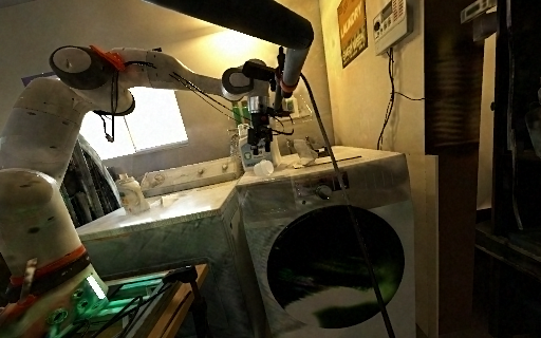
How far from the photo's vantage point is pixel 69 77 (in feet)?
1.258

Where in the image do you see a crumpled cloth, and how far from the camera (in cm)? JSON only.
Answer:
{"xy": [308, 153], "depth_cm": 74.3}

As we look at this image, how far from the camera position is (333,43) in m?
1.252

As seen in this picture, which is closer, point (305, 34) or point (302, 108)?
point (305, 34)

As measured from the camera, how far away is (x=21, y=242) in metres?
0.359

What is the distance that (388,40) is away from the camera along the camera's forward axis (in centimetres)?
72.5

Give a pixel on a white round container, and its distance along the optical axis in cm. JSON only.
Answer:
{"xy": [259, 171], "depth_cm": 69.2}

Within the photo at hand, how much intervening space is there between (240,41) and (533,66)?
1.607 m

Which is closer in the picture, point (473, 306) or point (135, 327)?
point (135, 327)

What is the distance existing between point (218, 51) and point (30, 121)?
4.461ft

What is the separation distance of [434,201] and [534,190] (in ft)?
1.333

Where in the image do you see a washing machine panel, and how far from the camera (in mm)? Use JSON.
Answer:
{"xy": [256, 194], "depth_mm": 649}

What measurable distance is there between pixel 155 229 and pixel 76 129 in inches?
17.17

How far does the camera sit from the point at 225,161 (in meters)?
1.247

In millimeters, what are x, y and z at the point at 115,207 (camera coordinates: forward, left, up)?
(1065, 1004, -250)

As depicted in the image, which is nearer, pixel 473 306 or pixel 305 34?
pixel 305 34

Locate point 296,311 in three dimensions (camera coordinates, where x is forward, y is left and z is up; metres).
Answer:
(0.694, -0.109, -0.601)

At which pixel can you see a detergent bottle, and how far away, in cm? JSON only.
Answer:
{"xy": [131, 202], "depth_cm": 84.4}

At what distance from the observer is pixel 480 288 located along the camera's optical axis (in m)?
1.029

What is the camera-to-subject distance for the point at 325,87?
146.7 centimetres

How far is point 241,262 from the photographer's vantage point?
2.726 feet
